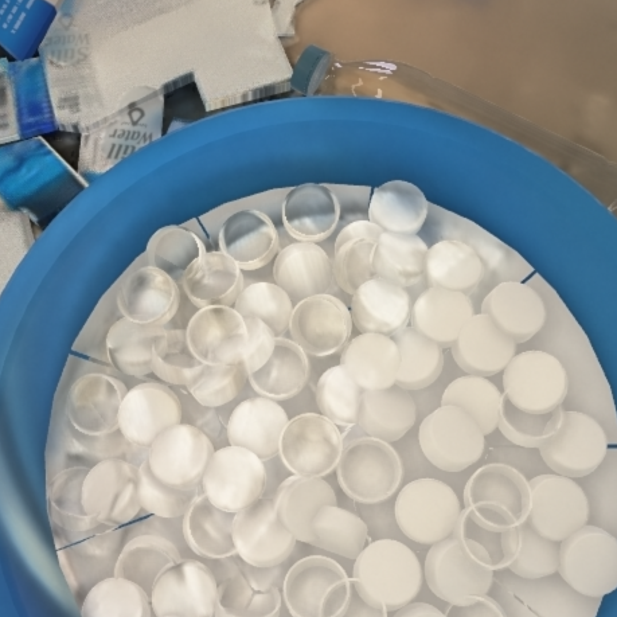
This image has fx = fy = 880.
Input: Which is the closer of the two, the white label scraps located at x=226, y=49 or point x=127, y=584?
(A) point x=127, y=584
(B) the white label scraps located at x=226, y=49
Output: A
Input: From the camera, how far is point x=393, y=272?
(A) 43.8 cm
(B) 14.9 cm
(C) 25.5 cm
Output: A
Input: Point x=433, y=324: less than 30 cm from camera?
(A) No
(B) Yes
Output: A
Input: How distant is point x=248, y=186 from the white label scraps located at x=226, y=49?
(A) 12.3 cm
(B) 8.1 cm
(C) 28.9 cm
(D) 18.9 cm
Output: A
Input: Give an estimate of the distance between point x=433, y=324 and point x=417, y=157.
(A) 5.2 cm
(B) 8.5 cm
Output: B
